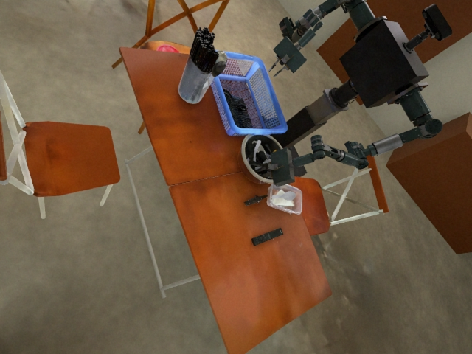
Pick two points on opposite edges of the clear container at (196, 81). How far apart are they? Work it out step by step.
Physical size ≈ 12.6 cm
Edge pixels: (182, 73), (208, 88)
Size in the image = √((208 − 182)² + (88 − 73)²) = 30 px
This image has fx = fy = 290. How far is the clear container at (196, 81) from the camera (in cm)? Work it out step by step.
Depth = focal length × physical size / size in the image = 290 × 12.6 / 30 = 121.8 cm
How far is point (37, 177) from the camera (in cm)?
121.7
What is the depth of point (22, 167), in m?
1.126
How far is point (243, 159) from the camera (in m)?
1.315
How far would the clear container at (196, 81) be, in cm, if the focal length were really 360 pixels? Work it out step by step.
Depth = focal length × physical size / size in the image = 360 × 12.6 / 30 = 151.2 cm
